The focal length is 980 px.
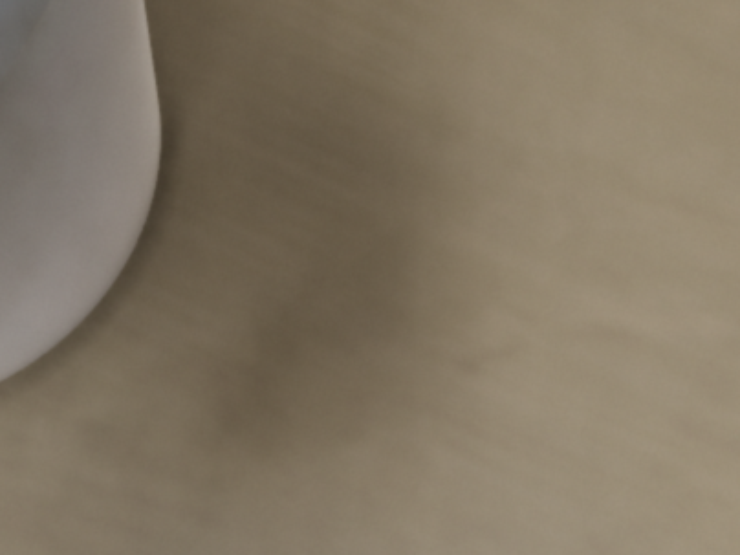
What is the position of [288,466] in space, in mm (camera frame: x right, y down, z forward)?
(-27, 63, 329)

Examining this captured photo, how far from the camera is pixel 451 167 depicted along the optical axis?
1.150 feet

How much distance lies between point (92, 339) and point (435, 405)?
11.7cm

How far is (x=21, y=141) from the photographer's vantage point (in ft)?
0.509

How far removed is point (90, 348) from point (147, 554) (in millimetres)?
69

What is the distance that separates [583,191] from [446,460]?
109mm

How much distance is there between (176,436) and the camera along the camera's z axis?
1.072 feet

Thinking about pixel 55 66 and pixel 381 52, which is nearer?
pixel 55 66

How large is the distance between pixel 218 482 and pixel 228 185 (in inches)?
3.95

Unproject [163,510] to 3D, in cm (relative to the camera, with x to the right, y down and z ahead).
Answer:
(-6.7, 7.5, 32.3)

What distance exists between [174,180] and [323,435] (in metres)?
0.101

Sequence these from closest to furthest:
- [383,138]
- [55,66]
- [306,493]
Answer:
[55,66] < [306,493] < [383,138]

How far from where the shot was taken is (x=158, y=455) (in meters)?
0.325

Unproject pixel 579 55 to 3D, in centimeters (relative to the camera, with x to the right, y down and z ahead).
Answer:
(7.9, -8.4, 36.3)

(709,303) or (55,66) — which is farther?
(709,303)

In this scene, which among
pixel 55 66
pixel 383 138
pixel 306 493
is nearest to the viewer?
pixel 55 66

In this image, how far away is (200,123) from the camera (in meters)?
0.344

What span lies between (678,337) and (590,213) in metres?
0.055

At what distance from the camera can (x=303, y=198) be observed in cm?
34.3

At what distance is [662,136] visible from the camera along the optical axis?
361 millimetres

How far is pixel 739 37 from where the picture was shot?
371mm

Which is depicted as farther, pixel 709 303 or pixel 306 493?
pixel 709 303

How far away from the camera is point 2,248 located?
184mm
